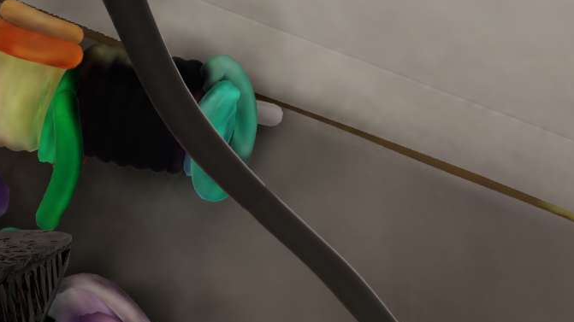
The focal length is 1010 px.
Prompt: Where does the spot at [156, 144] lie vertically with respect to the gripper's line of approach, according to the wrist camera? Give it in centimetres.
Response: Target offset 0.8 cm down.

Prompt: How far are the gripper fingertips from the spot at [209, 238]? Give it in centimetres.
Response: Close to 7.9 cm.

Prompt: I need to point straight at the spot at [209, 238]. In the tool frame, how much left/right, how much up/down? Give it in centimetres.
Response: It's 0.4 cm right and 3.2 cm down.

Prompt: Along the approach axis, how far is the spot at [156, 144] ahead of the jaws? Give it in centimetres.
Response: 4.9 cm forward.

